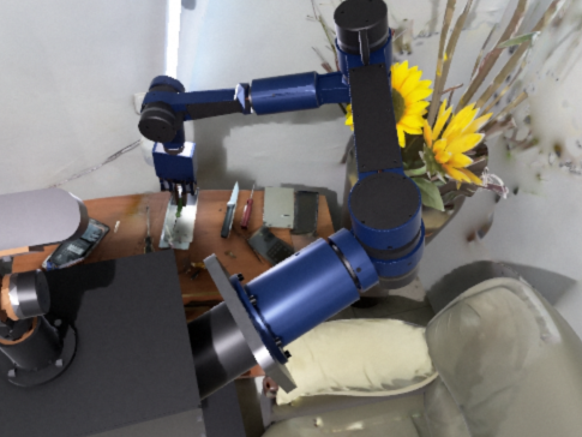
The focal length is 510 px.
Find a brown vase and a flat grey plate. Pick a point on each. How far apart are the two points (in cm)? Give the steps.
Brown vase: pixel (426, 127), depth ≈ 111.8 cm
Flat grey plate: pixel (279, 214), depth ≈ 123.1 cm
Difference in the image plane ≈ 37.8 cm
Depth difference = 123.1 − 111.8 = 11.3 cm
Total distance = √(difference in the image plane² + depth difference²) = √(37.8² + 11.3²) = 39.5 cm
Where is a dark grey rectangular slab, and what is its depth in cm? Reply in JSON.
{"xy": [301, 222], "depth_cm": 122.4}
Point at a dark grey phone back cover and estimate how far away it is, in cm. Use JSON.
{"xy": [279, 247], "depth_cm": 118.0}
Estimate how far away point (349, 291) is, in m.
0.617
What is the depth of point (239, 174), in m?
1.597
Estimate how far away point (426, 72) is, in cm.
144.3
